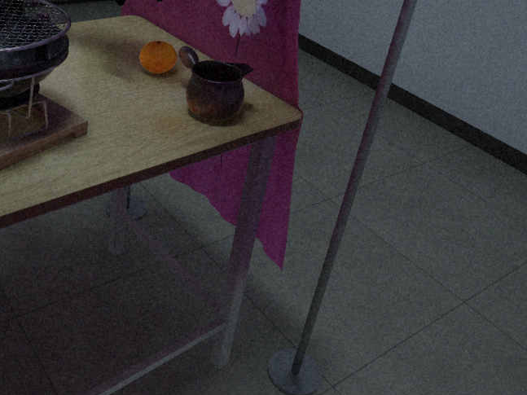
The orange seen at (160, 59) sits 45.9 inches from the camera.
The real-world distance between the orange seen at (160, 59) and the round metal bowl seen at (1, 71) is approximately 16.8 inches.
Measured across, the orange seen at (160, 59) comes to 3.0 inches.
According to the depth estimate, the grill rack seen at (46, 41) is 32.0 inches from the camera.
